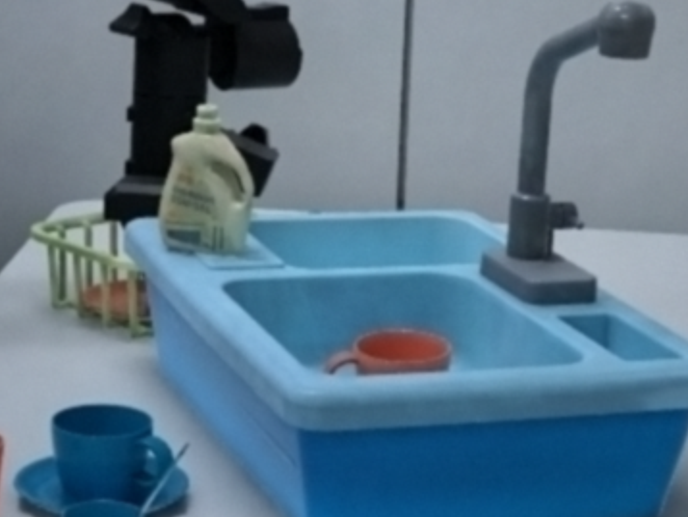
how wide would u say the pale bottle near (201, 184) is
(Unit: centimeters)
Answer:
6
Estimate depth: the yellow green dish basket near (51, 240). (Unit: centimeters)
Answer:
150
